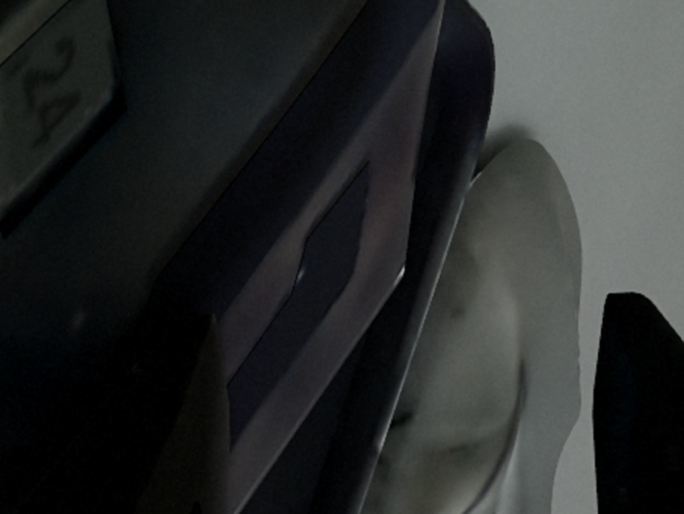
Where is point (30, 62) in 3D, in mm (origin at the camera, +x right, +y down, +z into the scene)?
(-17, -11, 75)

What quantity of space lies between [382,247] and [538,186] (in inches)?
2.28

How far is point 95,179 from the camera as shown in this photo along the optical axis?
87mm

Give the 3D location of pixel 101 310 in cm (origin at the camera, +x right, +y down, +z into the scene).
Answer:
(-1.7, 0.4, 9.7)

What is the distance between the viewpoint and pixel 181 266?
4.18 inches

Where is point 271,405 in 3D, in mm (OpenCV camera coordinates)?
(-8, 16, 147)

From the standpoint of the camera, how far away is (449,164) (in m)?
0.18

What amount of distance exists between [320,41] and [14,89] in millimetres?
41

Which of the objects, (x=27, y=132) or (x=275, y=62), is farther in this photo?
(x=275, y=62)

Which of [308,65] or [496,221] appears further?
[496,221]

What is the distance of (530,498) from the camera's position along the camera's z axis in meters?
0.23

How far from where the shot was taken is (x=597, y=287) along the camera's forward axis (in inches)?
12.65

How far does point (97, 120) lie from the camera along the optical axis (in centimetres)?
8.4

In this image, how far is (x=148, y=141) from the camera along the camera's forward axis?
0.09 m

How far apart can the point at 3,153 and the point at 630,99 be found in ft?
0.76

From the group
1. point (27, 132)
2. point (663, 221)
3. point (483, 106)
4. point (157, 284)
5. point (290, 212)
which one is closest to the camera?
point (27, 132)

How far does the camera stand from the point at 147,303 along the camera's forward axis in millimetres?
104

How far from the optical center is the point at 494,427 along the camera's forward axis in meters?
0.20

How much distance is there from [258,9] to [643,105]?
22.2 cm

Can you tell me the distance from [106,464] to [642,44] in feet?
0.73

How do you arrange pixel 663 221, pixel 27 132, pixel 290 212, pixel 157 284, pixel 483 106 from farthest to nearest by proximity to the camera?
pixel 663 221, pixel 483 106, pixel 290 212, pixel 157 284, pixel 27 132

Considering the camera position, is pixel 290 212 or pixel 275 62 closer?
pixel 275 62

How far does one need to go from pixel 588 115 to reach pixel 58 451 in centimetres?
18.2
